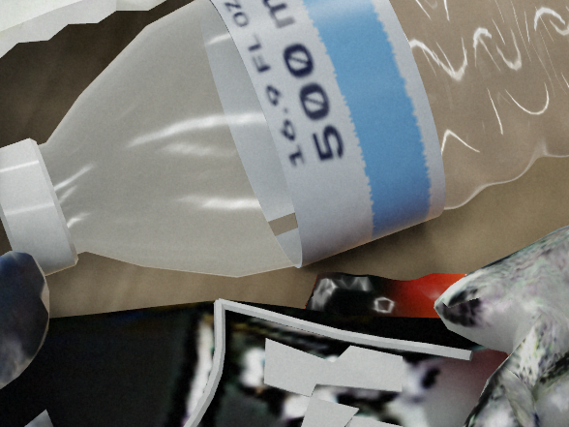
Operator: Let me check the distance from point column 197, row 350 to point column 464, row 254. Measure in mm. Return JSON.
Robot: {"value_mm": 67}
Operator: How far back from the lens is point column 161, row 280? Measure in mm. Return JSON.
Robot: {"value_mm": 398}
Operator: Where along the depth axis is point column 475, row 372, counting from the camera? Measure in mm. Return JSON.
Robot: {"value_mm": 343}
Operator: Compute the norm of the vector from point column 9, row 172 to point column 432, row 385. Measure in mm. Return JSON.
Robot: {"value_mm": 96}
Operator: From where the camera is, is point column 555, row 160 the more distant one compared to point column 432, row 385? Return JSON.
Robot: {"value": true}
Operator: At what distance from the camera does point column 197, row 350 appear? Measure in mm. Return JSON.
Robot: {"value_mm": 358}
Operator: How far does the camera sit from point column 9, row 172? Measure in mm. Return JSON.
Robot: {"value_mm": 363}
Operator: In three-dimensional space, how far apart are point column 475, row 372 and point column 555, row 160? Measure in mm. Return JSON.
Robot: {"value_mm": 79}
